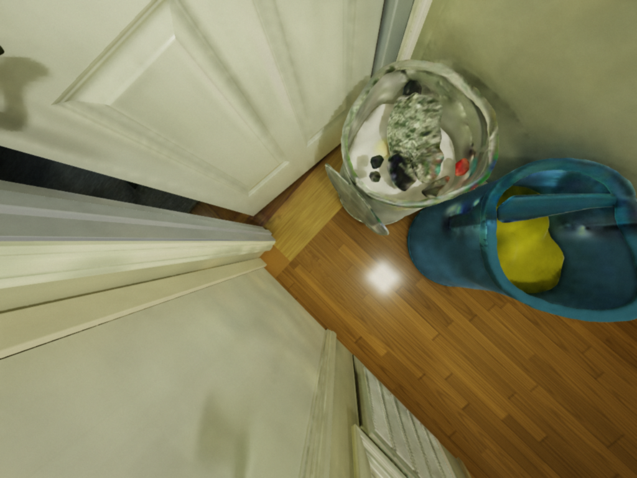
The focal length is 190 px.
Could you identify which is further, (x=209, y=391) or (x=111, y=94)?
(x=209, y=391)

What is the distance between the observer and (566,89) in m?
0.462

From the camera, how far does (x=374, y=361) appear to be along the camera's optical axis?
104.4cm

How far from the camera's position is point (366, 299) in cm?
105.1

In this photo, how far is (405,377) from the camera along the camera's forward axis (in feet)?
3.360

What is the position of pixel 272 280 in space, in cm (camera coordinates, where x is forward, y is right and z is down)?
(105.9, -25.2, 22.8)

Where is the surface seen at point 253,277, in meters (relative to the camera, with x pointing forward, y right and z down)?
(0.920, -0.312, 0.187)

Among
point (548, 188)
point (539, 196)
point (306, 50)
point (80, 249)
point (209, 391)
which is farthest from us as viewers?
point (548, 188)

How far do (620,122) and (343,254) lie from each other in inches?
35.87

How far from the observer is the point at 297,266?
1.098 meters

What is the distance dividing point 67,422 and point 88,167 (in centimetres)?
42.9

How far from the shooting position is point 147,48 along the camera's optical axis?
310mm

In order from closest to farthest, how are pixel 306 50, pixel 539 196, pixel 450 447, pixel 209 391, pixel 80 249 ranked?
1. pixel 80 249
2. pixel 209 391
3. pixel 306 50
4. pixel 539 196
5. pixel 450 447

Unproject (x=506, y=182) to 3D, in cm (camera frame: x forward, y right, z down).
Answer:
(54.3, 53.1, -16.1)

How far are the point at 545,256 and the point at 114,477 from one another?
1.113m

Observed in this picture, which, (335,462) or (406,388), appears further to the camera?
(406,388)

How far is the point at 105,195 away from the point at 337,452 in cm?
181.8

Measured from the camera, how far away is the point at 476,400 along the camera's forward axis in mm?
983

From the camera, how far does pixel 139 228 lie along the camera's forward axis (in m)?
0.379

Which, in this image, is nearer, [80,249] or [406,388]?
[80,249]

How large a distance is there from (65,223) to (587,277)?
1.239m

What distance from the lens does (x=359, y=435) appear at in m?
0.589

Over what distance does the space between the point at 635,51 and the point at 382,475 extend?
111.8cm
